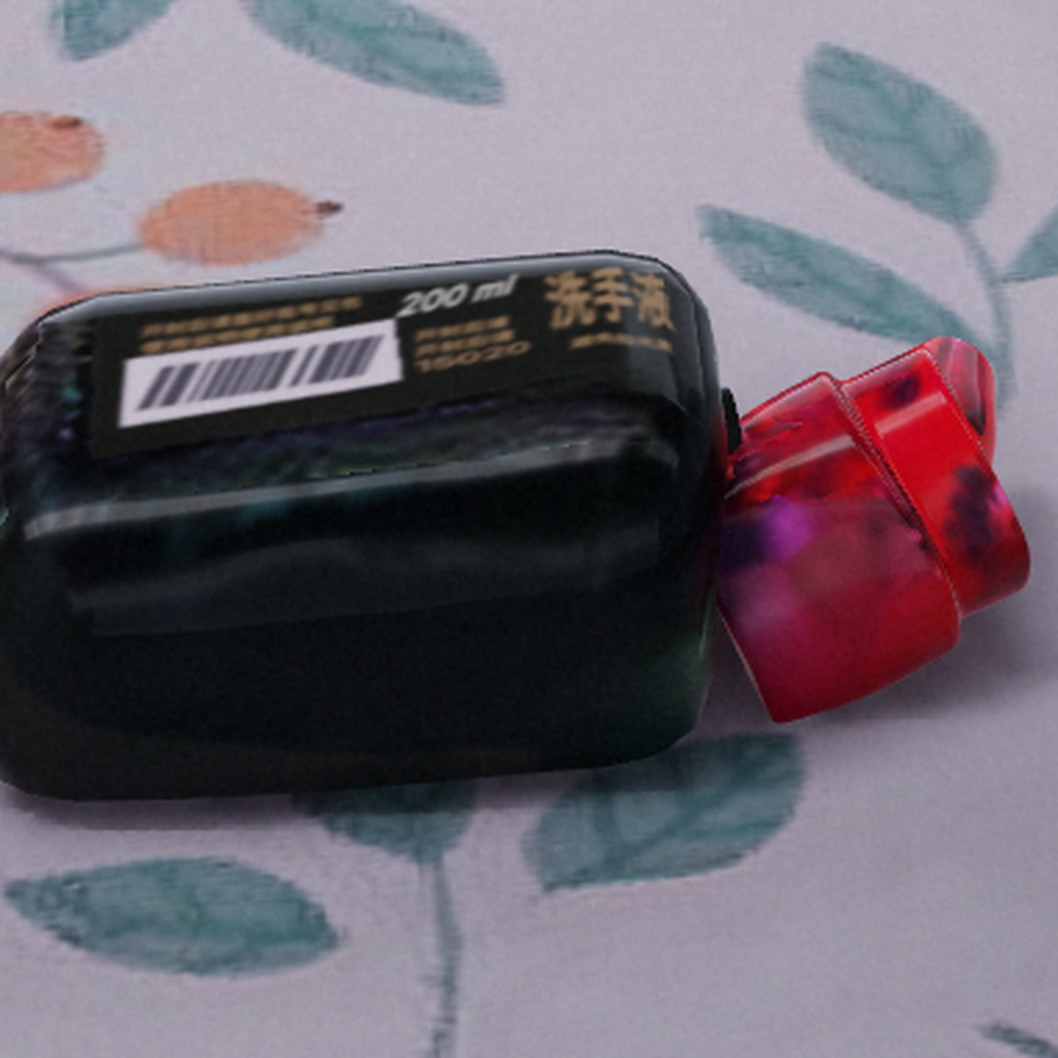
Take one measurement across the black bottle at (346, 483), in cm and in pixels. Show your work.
Real size ≈ 5.6 cm
Edges: (328, 272), (372, 788)
Size in the image = √((372 − 328)² + (788 − 272)²) = 518 px
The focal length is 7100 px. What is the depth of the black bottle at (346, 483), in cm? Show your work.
Depth = focal length × real size / size in the image = 7100 × 5.6 / 518 = 76.8 cm
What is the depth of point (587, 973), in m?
0.702
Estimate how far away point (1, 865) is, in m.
0.721
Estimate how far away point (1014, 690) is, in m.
0.743
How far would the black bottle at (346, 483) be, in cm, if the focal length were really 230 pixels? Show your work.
Depth = focal length × real size / size in the image = 230 × 5.6 / 518 = 2.5 cm
